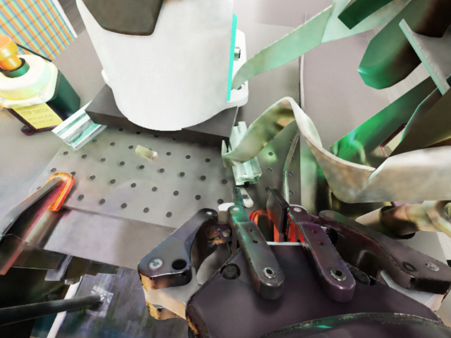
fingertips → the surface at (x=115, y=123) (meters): 0.18
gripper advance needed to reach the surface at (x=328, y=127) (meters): 0.13
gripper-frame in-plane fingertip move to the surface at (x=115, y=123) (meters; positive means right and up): -0.15, 0.06
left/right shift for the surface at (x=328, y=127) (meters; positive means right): 0.13
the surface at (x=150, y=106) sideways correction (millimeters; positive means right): -98
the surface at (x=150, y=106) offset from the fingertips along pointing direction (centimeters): 4
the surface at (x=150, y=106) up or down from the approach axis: up
